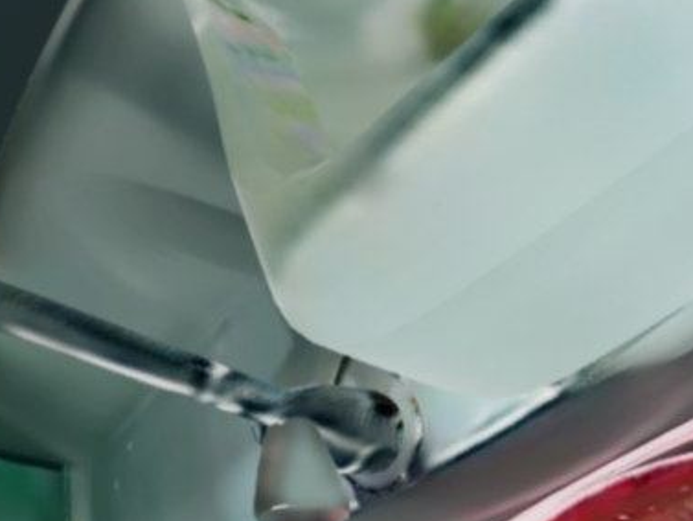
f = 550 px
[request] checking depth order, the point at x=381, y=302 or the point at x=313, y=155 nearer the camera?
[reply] Out of the point at x=381, y=302 and the point at x=313, y=155, closest to the camera is the point at x=381, y=302.
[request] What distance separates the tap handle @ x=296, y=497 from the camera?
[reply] In this image, the depth of the tap handle @ x=296, y=497 is roughly 17 cm.
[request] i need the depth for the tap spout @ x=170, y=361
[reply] From the viewpoint of this photo, the tap spout @ x=170, y=361 is 18 cm away.
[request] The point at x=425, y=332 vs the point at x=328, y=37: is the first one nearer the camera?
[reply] Yep.
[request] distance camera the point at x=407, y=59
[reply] The range from the camera to the point at x=407, y=59 is 22 cm.
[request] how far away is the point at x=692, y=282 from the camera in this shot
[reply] Measured from the camera, the point at x=692, y=282 is 7 cm away.
